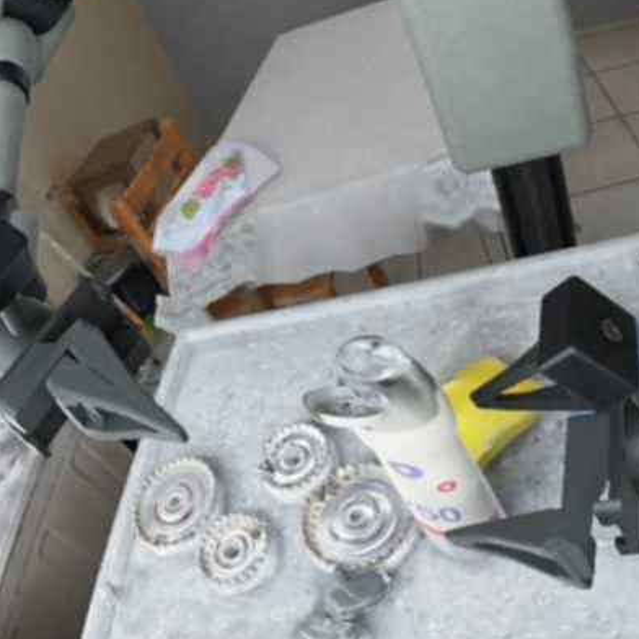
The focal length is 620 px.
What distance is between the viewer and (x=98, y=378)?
12.62 inches

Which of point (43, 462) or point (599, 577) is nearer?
point (599, 577)

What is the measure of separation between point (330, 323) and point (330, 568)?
26.5 centimetres

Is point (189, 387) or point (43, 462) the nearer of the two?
point (189, 387)

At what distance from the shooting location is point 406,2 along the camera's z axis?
538 millimetres

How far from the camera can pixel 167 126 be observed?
156.6 centimetres

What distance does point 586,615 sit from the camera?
0.337 meters

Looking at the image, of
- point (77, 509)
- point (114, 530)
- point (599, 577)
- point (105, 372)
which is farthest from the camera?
point (77, 509)

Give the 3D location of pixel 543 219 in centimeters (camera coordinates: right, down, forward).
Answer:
(32.8, -14.5, 85.2)

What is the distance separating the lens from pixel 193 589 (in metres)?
0.474

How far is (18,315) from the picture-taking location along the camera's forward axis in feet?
1.076

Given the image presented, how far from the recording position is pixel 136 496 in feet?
1.781

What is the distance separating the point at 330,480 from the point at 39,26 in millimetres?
509

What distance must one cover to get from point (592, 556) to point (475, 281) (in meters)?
0.342

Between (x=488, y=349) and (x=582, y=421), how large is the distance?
25.0 centimetres

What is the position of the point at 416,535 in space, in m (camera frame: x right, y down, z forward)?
(0.067, 0.156, 0.422)

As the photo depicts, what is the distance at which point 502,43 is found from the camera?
550 millimetres
